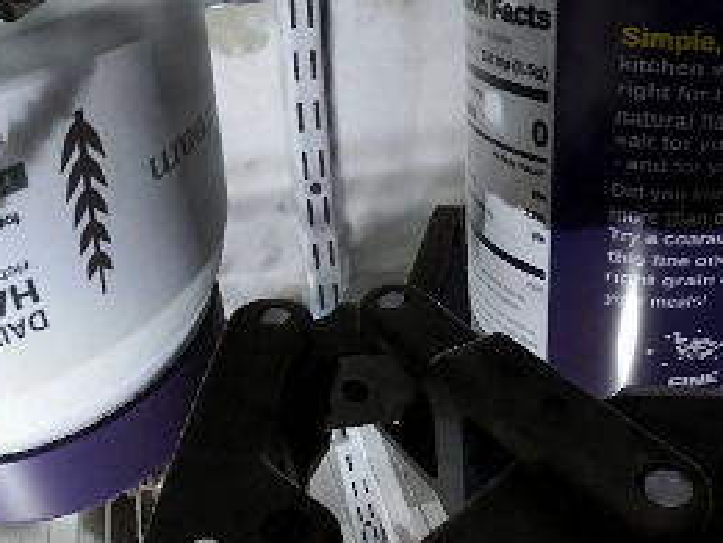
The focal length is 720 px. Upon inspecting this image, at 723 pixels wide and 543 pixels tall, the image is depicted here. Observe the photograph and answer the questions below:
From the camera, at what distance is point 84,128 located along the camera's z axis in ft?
0.321

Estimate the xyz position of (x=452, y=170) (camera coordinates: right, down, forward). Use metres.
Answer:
(0.062, -0.069, 0.484)

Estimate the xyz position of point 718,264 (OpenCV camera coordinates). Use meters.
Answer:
(0.066, -0.001, 0.122)

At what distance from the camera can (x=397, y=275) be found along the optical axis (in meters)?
0.134

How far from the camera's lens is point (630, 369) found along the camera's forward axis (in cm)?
13.7

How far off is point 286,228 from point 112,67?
379mm

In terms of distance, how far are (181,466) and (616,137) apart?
0.086 metres

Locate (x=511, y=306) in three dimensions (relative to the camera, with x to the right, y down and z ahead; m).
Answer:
(0.032, 0.007, 0.150)

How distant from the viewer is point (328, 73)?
43.4cm

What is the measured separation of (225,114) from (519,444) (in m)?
0.383

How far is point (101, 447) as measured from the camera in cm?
12.5

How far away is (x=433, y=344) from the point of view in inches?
4.08

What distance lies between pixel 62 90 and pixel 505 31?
0.076 m

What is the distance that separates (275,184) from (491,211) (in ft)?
1.079

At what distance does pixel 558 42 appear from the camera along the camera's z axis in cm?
11.4

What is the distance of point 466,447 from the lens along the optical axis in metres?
0.097

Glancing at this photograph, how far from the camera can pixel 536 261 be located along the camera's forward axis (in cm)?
13.9
